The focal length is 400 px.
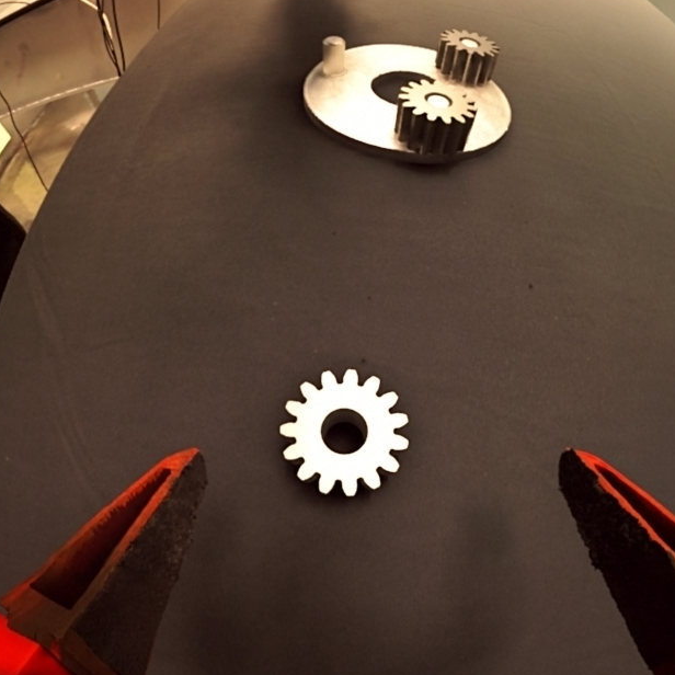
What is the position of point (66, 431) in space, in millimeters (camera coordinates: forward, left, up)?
(151, 125, -41)

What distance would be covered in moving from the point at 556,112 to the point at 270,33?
0.803ft

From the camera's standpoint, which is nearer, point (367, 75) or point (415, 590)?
point (415, 590)

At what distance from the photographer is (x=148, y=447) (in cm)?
14.9

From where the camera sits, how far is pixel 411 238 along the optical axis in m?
0.186

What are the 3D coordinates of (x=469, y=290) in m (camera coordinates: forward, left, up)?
(0.175, -0.060, 0.022)

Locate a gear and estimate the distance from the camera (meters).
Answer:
[445, 127], 0.175 meters

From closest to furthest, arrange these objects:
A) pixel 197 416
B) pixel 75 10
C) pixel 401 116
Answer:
pixel 197 416
pixel 401 116
pixel 75 10

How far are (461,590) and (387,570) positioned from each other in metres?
0.031

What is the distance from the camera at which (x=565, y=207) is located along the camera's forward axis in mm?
197

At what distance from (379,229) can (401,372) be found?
0.236ft

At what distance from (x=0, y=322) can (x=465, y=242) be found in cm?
25.8

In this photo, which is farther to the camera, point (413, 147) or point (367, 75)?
point (367, 75)

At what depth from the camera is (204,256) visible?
0.183 meters

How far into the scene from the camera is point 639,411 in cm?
15.1

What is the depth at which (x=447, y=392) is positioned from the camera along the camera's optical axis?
15.7 cm

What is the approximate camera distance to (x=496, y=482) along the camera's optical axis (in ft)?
0.467

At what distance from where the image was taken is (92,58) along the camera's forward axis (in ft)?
3.252
